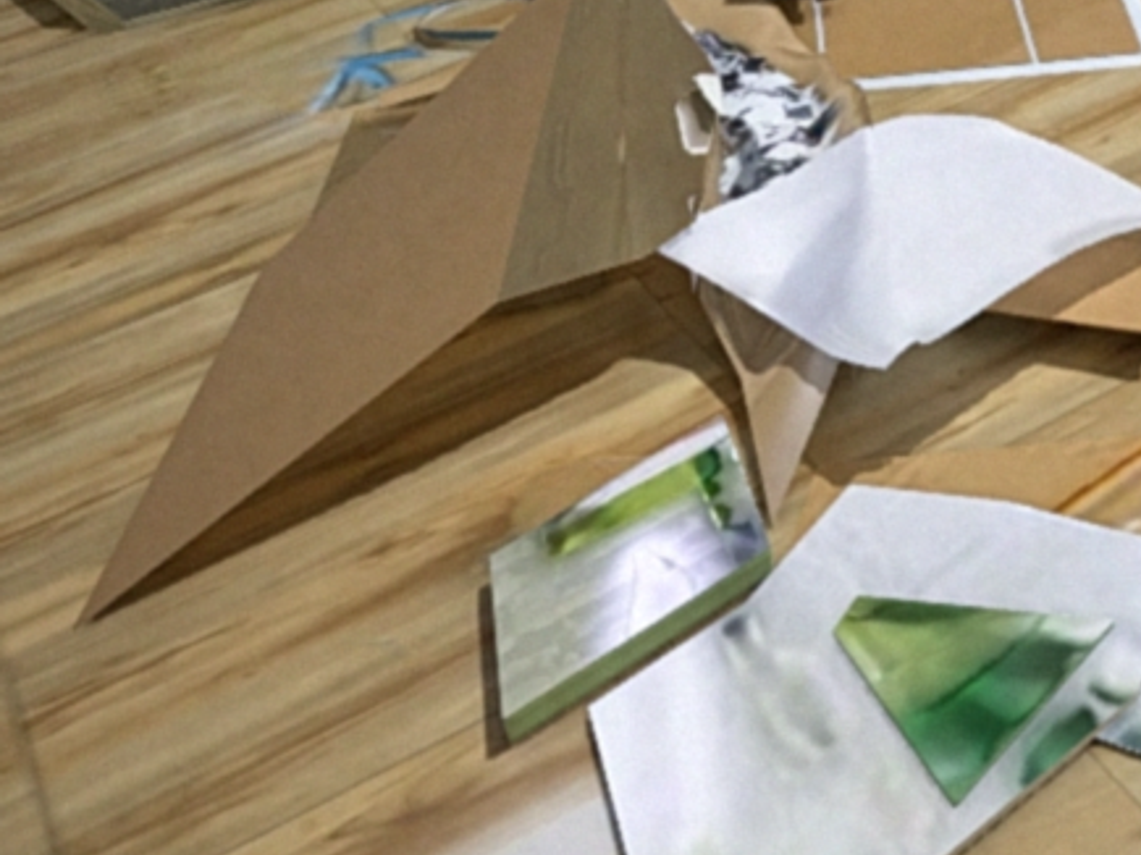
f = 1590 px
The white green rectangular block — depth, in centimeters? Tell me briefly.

From where the picture was taken, the white green rectangular block is about 114.9cm away.

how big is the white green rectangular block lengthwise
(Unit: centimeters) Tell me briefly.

The length of the white green rectangular block is about 22.5cm.

